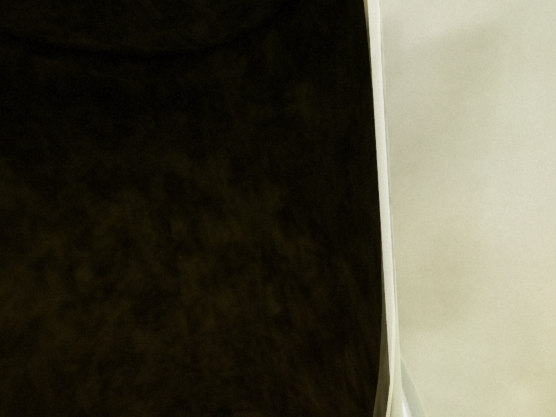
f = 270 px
Need depth of the spot at (411, 268) from the camera. (Unit: cm)
Answer:
about 17.6 cm
Tell me the distance between the camera and the spot at (125, 20). (Unit: cm)
Answer:
about 3.2 cm
depth from camera for the spot at (435, 374)
(Unit: cm)
Answer:
about 18.0 cm
How much is the distance from the spot at (435, 374) to the spot at (272, 224), in cm?
Answer:
about 20.0 cm
